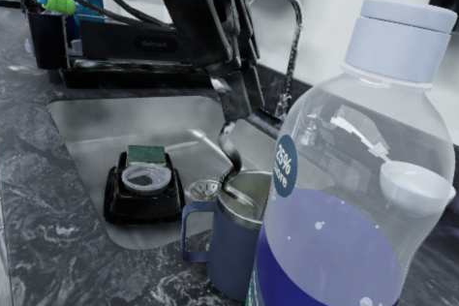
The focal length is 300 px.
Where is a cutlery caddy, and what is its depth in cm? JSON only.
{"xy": [48, 47], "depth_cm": 67.0}
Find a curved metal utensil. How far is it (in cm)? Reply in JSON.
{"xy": [232, 172], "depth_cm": 27.8}
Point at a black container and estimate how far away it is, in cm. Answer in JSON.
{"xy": [131, 212], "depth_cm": 56.1}
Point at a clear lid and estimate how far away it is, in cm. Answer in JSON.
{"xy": [145, 176], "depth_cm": 60.1}
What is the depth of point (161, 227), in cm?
57.4
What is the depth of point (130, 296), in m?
0.28
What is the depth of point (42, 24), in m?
0.65
